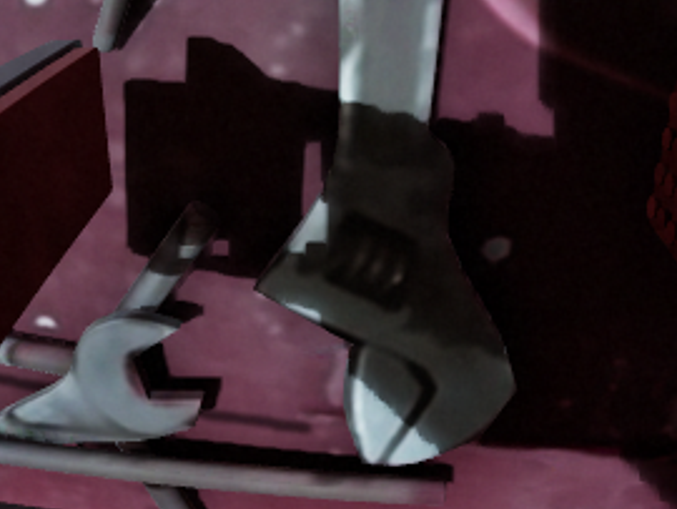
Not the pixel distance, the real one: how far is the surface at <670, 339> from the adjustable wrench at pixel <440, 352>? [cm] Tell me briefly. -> Somewhere around 5.3 cm.
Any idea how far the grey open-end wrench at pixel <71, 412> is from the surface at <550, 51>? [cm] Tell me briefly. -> Somewhere around 12.3 cm.
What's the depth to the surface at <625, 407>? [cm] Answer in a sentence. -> Its depth is about 15.5 cm.
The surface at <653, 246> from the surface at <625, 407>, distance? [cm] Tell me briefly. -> Somewhere around 3.9 cm.
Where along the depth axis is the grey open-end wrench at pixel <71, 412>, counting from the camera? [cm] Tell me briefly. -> About 14.9 cm.
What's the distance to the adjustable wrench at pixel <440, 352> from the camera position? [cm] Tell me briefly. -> Estimated at 14.3 cm.
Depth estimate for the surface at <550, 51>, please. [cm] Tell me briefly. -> Around 12.9 cm.
